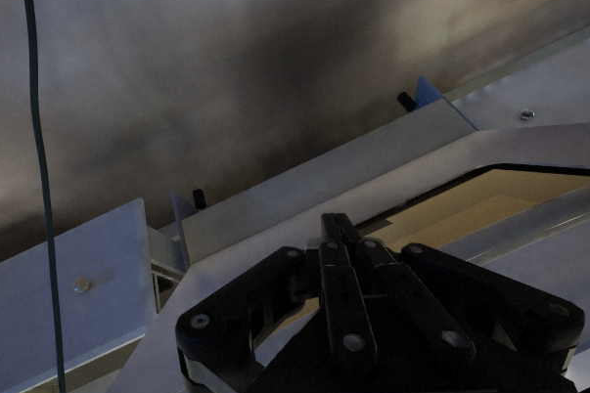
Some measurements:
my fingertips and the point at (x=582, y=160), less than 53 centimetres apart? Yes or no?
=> yes
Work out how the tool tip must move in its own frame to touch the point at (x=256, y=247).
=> left 8.2 centimetres, down 20.7 centimetres and forward 33.6 centimetres
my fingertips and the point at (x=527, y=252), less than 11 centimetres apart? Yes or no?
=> no
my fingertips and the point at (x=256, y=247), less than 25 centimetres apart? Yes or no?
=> no
